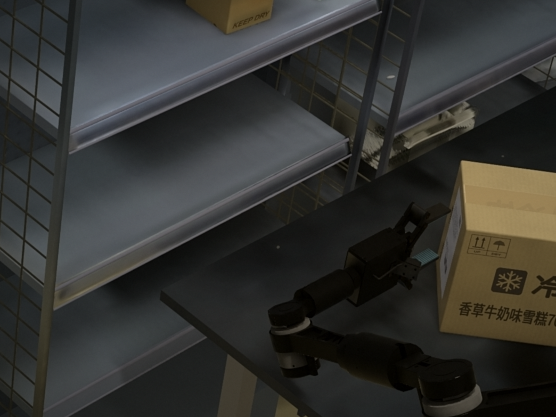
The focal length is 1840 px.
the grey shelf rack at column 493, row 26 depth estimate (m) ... 3.68
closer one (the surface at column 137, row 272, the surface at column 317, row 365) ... surface at column 317, row 365
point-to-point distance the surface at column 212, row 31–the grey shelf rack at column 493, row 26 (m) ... 0.90
